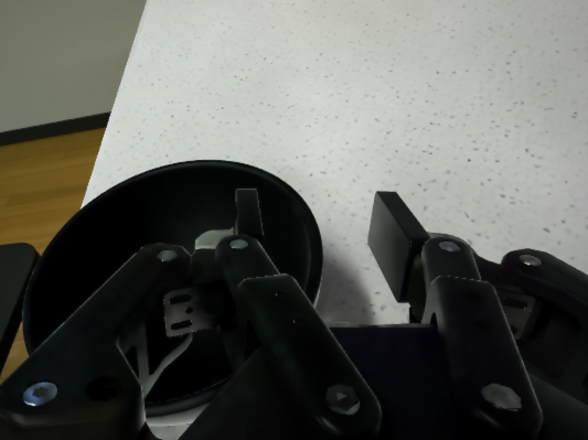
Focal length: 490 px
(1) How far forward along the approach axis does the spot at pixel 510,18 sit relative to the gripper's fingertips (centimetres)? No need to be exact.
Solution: ~23 cm
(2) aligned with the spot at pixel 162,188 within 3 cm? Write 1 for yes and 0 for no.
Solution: 0
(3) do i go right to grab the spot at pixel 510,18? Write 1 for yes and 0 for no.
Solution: 1
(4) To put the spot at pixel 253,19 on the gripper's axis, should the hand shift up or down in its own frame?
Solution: up
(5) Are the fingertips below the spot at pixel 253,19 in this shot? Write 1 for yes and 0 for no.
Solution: 1
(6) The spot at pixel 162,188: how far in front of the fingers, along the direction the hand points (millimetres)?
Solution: ~65 mm
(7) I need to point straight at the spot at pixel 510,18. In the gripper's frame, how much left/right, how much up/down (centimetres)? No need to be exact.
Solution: 18 cm to the right and 5 cm up
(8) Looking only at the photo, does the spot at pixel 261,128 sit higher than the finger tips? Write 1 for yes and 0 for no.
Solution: 1
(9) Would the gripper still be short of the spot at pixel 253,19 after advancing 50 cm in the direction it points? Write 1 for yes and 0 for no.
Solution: 0
